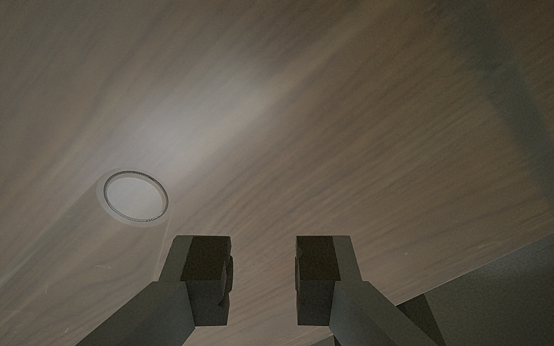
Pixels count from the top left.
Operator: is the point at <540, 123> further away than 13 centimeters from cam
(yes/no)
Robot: Yes.
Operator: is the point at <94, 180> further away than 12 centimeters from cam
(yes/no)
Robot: Yes.
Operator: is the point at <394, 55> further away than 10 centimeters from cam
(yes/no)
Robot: Yes.
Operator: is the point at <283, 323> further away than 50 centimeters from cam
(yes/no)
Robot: No.
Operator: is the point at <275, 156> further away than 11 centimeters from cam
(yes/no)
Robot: Yes.
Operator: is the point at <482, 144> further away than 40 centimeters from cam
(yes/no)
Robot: No.
